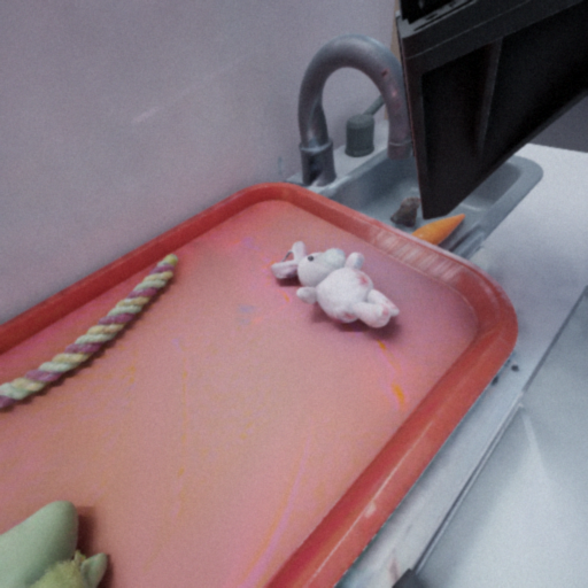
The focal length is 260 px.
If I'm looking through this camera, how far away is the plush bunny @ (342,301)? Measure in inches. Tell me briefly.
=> Roughly 6.8 inches.
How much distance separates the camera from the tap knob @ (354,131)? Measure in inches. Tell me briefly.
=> Approximately 13.5 inches.
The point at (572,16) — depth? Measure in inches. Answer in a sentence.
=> The depth is 3.1 inches.
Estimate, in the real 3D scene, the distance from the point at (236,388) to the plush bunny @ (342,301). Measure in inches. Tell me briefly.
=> Straight line: 3.7 inches.
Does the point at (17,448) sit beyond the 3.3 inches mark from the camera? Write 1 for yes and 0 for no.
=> 1
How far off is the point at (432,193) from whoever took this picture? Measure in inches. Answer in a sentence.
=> It's about 5.2 inches away.
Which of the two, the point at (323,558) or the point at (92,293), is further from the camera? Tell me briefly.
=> Farther: the point at (92,293)
